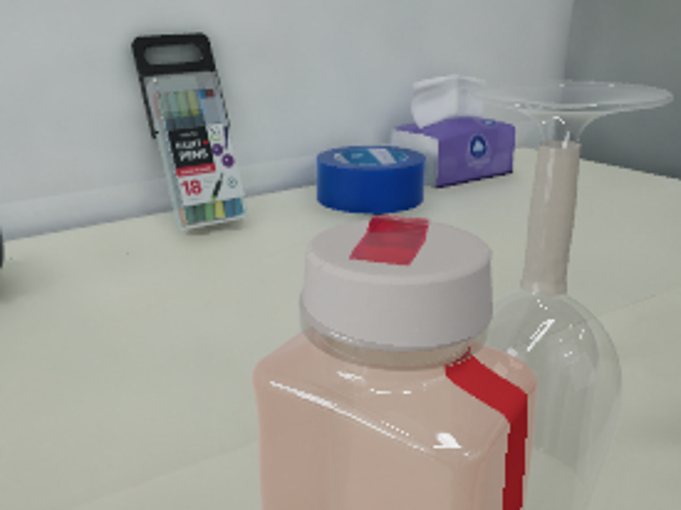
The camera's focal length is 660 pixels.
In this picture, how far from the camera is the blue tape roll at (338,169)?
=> 68.8 cm
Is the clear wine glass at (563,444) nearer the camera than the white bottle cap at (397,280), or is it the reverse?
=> the white bottle cap
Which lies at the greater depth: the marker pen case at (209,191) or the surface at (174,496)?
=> the marker pen case at (209,191)
